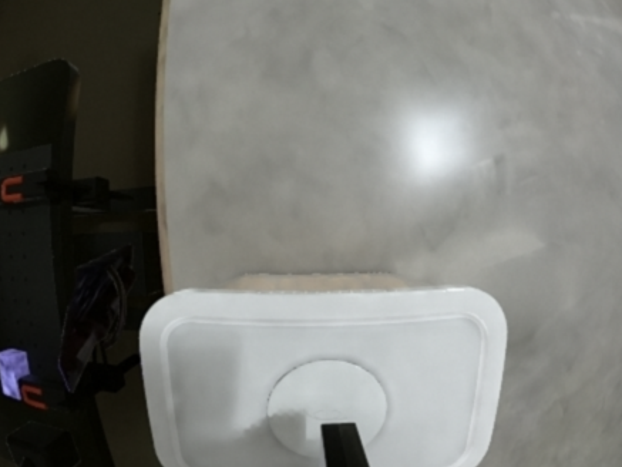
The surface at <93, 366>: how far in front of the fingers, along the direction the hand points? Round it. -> 0.25 m
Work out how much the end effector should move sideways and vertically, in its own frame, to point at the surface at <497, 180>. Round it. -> 0.18 m right and 0.12 m up
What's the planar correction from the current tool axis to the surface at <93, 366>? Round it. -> 0.27 m left and 0.10 m down
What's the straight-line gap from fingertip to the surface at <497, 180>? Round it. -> 0.28 m
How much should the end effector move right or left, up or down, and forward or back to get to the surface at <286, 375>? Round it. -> 0.02 m left, 0.01 m up and 0.03 m forward
